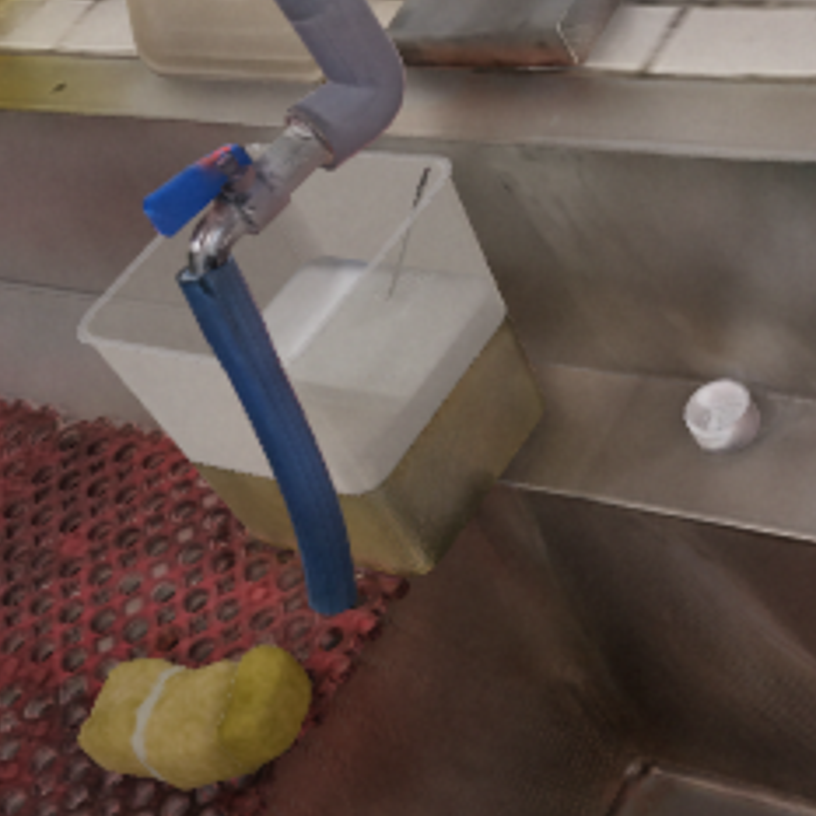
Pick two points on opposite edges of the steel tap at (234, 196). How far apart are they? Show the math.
True size ≈ 5.9 cm
Edges: (189, 242), (311, 120)
Size in pixels = sqrt((311 - 189)^2 + (242 - 120)^2) = 173 px
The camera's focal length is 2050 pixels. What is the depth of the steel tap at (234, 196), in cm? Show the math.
Depth = focal length * true size / size in pixels = 2050 * 5.9 / 173 = 69.9 cm
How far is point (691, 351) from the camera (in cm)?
97.6
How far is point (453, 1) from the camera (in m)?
0.959
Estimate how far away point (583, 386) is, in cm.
102.6
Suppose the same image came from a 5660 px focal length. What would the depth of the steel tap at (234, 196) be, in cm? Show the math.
Depth = focal length * true size / size in pixels = 5660 * 5.9 / 173 = 193.0 cm
